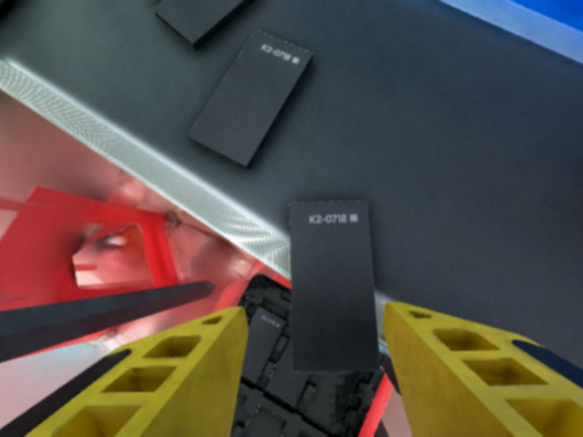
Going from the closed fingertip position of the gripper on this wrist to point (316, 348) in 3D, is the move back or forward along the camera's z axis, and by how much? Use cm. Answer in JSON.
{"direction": "forward", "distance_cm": 3.2}

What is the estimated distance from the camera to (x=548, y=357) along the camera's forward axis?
0.160 feet

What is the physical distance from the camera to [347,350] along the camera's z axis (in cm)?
12.1

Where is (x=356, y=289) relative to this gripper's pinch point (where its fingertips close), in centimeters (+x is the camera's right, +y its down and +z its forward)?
(2.6, 0.1, 3.6)

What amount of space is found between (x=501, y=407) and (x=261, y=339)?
332mm

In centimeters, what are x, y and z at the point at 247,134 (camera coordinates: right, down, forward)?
(-2.6, -5.3, 15.0)

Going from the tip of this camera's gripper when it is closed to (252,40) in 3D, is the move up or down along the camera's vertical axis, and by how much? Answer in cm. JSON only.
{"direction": "up", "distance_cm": 15.7}

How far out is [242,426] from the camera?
315mm

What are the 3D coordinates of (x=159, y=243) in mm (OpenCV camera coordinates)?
(-434, 81, 826)

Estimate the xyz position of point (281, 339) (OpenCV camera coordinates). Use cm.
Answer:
(-1.1, 16.4, 32.8)

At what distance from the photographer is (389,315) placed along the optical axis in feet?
0.268

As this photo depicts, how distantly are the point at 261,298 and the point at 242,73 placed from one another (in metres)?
0.275

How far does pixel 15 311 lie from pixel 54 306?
0.045m

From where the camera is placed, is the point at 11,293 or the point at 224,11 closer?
the point at 224,11

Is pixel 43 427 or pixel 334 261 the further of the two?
pixel 334 261

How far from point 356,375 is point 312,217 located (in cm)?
28.8

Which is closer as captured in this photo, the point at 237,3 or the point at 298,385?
the point at 237,3

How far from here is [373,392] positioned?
306 mm

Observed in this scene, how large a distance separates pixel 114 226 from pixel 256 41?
70.6 centimetres

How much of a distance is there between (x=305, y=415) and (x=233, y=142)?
13.82 inches

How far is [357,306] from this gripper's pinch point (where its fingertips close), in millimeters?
45

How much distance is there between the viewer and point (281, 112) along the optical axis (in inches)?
6.07

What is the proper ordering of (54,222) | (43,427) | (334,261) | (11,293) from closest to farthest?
(43,427) → (334,261) → (11,293) → (54,222)

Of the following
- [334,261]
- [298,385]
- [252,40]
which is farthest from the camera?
[298,385]

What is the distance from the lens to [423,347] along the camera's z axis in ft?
0.192

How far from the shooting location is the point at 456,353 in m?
0.052

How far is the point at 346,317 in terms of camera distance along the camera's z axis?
4.88 inches
